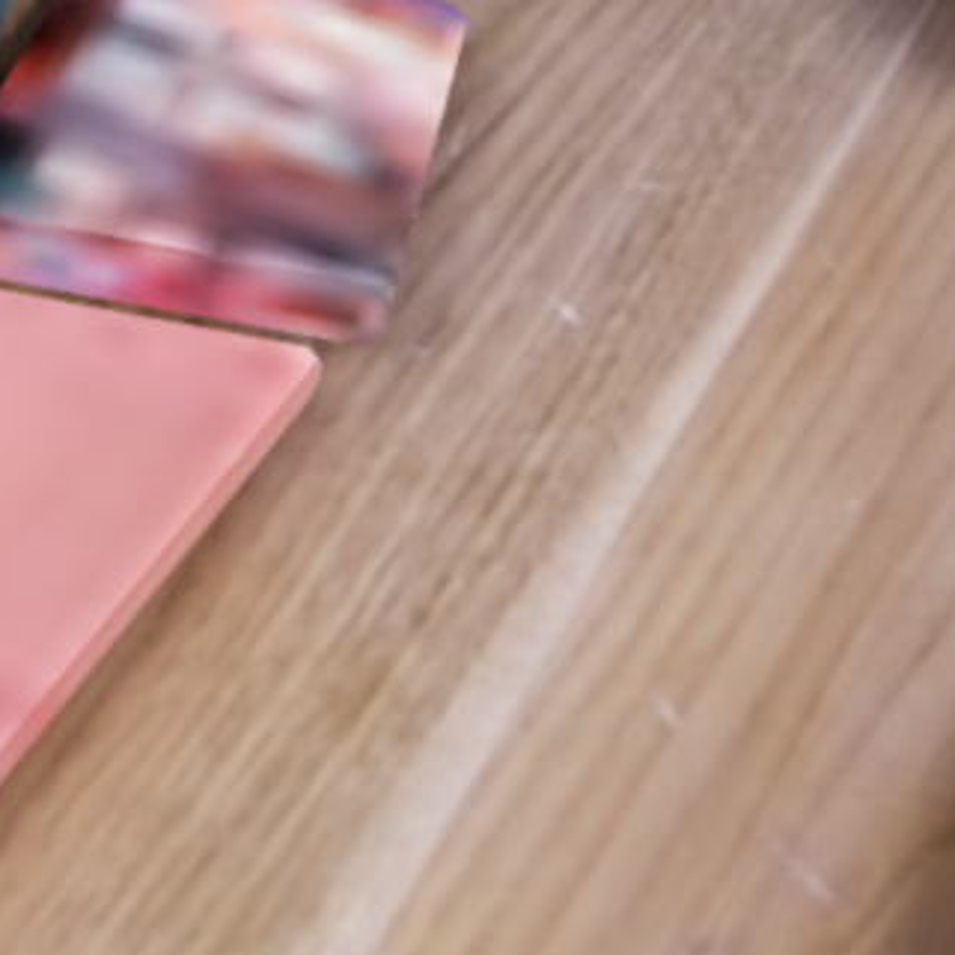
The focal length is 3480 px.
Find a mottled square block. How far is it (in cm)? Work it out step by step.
Position in the image: (281, 105)
Edge pixels: (6, 77), (422, 191)
Size in the image = sqrt((422 - 6)^2 + (191 - 77)^2) = 431 px
Actual size ≈ 7.4 cm
Depth = focal length * actual size / size in the image = 3480 * 7.4 / 431 = 59.7 cm
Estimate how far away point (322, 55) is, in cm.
62.1
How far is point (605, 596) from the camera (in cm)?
55.8
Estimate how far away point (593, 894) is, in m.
0.513
